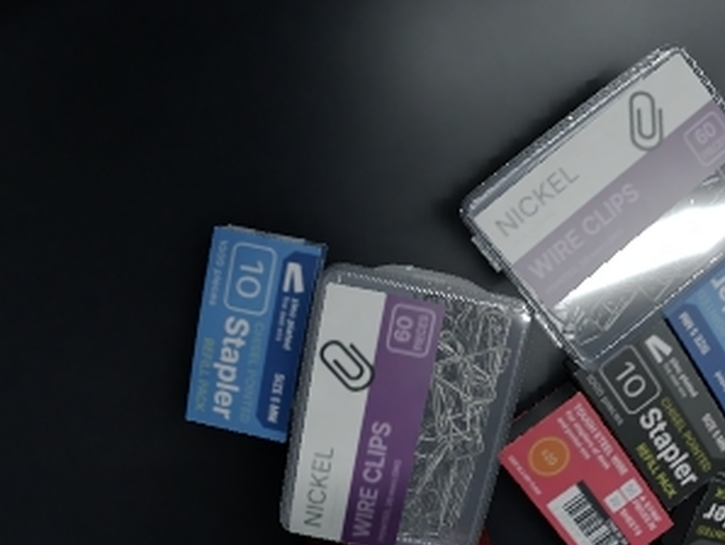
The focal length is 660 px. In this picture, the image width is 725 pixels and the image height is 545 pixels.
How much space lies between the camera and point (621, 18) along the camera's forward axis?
0.521 feet

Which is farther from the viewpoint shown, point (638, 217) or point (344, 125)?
point (344, 125)

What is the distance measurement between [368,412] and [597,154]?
0.078 m

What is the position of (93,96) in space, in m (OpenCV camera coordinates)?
(-0.075, -0.051, 0.171)

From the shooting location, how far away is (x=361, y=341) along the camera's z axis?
14.7 centimetres

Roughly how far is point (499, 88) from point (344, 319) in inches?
2.83

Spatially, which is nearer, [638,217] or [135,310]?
[638,217]

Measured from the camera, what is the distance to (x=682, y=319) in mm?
153

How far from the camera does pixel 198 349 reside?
0.163 meters

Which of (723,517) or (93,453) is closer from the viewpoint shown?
(723,517)

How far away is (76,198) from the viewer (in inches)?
6.88

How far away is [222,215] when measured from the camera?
17.2cm

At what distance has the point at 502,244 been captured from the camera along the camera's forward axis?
5.62 inches

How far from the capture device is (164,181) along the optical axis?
0.566 feet

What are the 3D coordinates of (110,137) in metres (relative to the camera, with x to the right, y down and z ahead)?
(-0.069, -0.039, 0.172)

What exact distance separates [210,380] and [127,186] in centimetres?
5.8

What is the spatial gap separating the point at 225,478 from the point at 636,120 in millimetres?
144

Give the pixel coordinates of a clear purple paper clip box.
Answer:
(662,173)
